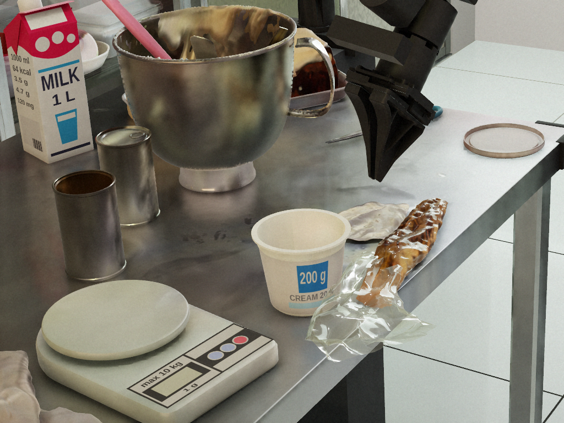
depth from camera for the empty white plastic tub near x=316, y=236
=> around 124 cm
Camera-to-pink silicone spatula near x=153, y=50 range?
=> around 148 cm
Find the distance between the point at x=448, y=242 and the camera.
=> around 133 cm
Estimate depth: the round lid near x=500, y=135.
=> around 159 cm
